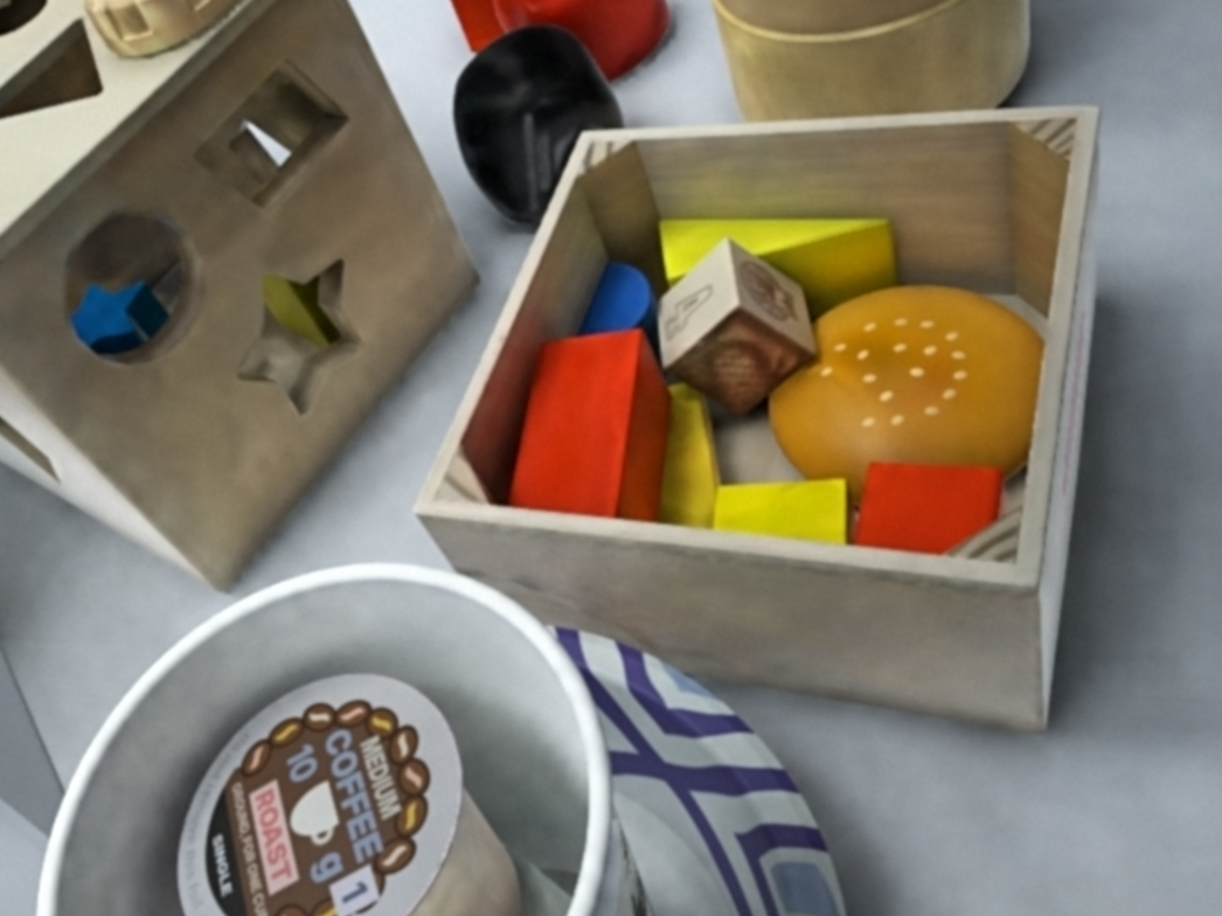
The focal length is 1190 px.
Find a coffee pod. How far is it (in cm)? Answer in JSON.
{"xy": [355, 798], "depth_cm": 18.7}
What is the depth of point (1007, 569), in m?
0.21
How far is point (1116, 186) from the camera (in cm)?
34.1
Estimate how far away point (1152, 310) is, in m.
0.31
